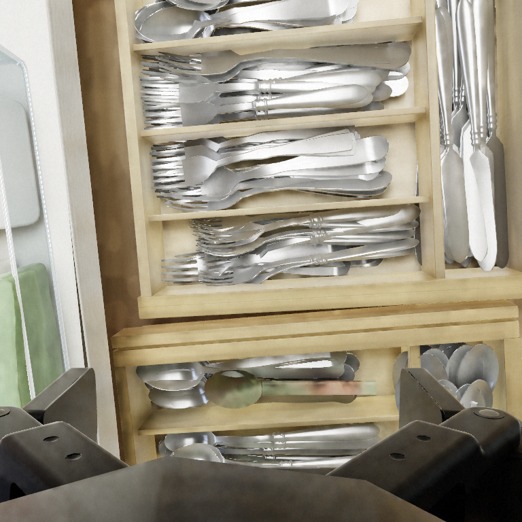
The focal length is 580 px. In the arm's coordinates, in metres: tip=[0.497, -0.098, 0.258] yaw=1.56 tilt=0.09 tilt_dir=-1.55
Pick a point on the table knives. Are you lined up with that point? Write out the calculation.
Table knives: at (476, 25)
Spot straight below the gripper: (288, 266)
Offset right in the picture ≈ 0.145 m
Offset up in the picture ≈ 0.193 m
Picture right, in the arm's axes = (cos(yaw), sin(yaw)) = (cos(1.56), sin(1.56)) = (0.011, 1.000)
Picture up, in the arm's axes = (-sin(yaw), cos(yaw)) = (-1.000, 0.011)
Move = offset right × picture right + offset up × picture up = 0.145 × (0.011, 1.000) + 0.193 × (-1.000, 0.011) = (-0.191, 0.147) m
Goal = tip + move = (0.497, -0.098) + (-0.191, 0.147) = (0.306, 0.049) m
Distance to move = √((-0.191)² + 0.147²) = 0.241 m
Lined up (within 0.02 m)? 0.241 ≥ 0.02, so no
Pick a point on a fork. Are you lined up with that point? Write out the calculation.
Fork: at (357, 164)
Spot straight below the gripper: (288, 266)
Offset right in the picture ≈ 0.056 m
Offset up in the picture ≈ 0.087 m
Picture right, in the arm's axes = (cos(yaw), sin(yaw)) = (cos(1.56), sin(1.56)) = (0.011, 1.000)
Picture up, in the arm's axes = (-sin(yaw), cos(yaw)) = (-1.000, 0.011)
Move = offset right × picture right + offset up × picture up = 0.056 × (0.011, 1.000) + 0.087 × (-1.000, 0.011) = (-0.086, 0.057) m
Goal = tip + move = (0.497, -0.098) + (-0.086, 0.057) = (0.411, -0.041) m
Distance to move = √((-0.086)² + 0.057²) = 0.103 m
Lined up (within 0.02 m)? 0.103 ≥ 0.02, so no
